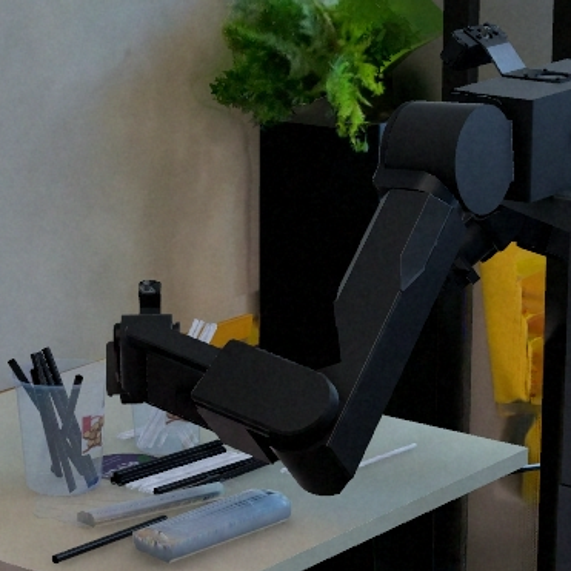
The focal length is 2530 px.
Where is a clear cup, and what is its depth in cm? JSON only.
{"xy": [77, 416], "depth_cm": 342.0}
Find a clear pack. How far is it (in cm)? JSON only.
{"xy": [117, 505], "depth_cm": 336.8}
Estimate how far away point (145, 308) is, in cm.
295.2
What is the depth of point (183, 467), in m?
3.56
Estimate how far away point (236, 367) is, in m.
2.65
